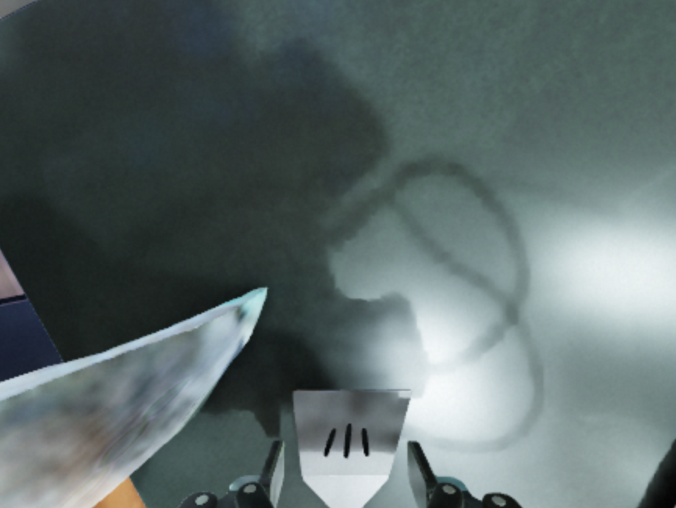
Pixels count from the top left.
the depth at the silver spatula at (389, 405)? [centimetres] 13.8 centimetres
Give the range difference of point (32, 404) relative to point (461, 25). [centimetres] -10.2 centimetres
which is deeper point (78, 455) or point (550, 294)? Point (550, 294)
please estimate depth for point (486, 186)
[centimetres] 17.3 centimetres
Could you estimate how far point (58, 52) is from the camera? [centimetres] 16.5 centimetres
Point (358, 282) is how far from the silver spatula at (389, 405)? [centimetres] 6.7 centimetres
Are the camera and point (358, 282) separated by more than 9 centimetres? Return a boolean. True
